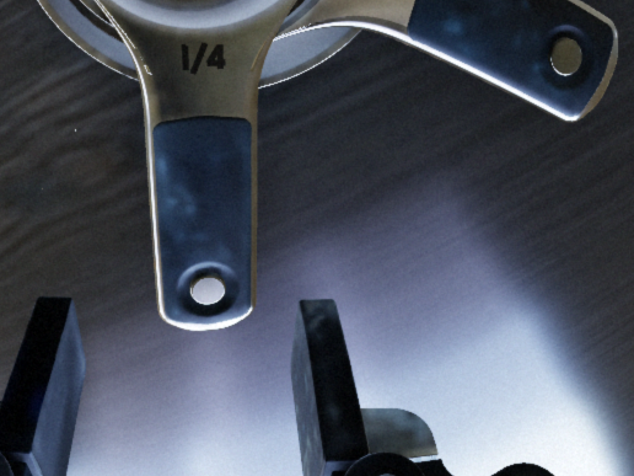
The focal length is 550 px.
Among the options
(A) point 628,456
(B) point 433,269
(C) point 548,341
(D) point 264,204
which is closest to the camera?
(D) point 264,204

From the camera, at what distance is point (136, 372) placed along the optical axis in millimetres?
213

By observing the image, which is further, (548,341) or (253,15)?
(548,341)

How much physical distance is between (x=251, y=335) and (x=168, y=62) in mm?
128

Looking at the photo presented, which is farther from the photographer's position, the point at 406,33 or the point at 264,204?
the point at 264,204

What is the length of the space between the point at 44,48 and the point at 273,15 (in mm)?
81

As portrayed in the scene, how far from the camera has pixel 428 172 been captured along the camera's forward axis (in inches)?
7.29

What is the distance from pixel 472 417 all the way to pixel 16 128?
0.783 feet

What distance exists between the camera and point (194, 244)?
0.125 m

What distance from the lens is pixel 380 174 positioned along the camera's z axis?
18.2cm

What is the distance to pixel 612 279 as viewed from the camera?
0.757 feet

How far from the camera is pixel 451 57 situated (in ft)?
0.378

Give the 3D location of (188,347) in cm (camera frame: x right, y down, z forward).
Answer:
(-4.9, 4.4, 20.9)

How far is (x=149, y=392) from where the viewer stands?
0.722 ft

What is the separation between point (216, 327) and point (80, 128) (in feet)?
0.253

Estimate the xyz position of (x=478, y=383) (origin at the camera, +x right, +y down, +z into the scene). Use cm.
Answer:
(7.7, 6.9, 24.7)

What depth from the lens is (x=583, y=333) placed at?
245mm
